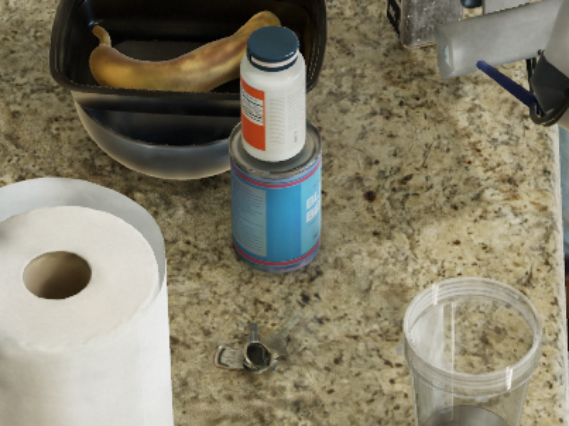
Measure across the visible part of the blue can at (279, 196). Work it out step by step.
Real span ≈ 7.1 cm
Endpoints: (231, 198), (320, 195)
Span in the image = √((320 − 231)² + (198 − 195)²) = 89 px
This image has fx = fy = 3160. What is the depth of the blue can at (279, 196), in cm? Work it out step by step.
Depth = focal length × real span ÷ span in the image = 3160 × 7.1 ÷ 89 = 252.1 cm
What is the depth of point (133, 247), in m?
2.20
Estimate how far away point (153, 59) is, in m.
2.65
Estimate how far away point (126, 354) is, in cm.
216.3
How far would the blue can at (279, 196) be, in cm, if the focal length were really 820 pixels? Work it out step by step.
Depth = focal length × real span ÷ span in the image = 820 × 7.1 ÷ 89 = 65.4 cm
